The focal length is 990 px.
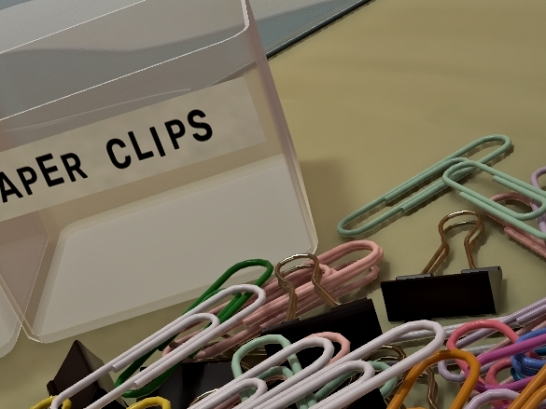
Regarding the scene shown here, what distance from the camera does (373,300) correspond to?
0.20 metres

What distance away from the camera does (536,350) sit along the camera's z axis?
15.8 cm

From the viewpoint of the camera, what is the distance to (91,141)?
20.3 centimetres

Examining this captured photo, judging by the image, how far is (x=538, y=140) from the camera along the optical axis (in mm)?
242

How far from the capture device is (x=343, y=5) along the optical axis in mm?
398

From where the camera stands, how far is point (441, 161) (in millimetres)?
243

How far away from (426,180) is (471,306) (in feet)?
0.20

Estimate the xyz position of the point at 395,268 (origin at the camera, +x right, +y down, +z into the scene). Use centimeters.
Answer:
(2.5, 1.3, 21.0)

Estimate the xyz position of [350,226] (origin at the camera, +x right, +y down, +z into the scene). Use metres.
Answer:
(0.018, 0.005, 0.233)

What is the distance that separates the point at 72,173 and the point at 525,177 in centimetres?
10.0

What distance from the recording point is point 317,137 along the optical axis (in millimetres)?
288

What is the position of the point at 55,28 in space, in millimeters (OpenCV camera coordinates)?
(-124, -100, 558)

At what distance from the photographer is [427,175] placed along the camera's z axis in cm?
24.0

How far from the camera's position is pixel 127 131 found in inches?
7.98
